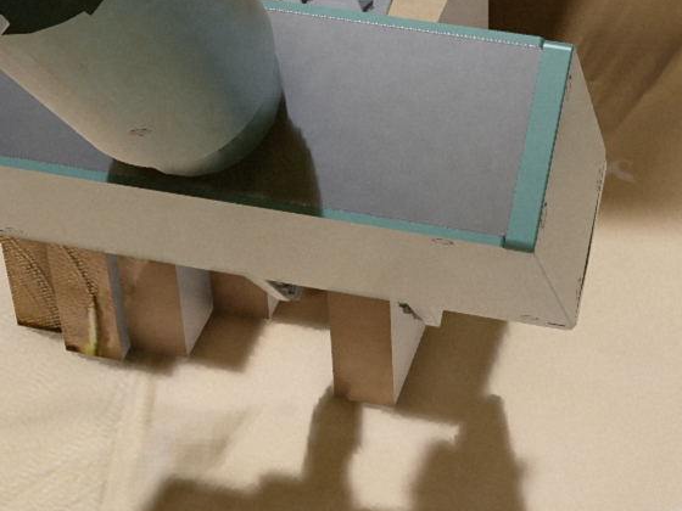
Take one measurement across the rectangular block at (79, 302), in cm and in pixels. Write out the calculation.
Actual size ≈ 2.1 cm
Edge pixels: (57, 306), (121, 295)
Size in the image = sqrt((121 - 57)^2 + (306 - 295)^2) = 65 px
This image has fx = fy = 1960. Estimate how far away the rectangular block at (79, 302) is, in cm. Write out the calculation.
Distance from the camera = focal length * actual size / size in the image = 1960 * 2.1 / 65 = 63.3 cm
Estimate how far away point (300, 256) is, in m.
0.438
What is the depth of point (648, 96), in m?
0.719
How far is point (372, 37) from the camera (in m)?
0.399
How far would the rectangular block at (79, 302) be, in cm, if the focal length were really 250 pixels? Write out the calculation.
Distance from the camera = focal length * actual size / size in the image = 250 * 2.1 / 65 = 8.1 cm
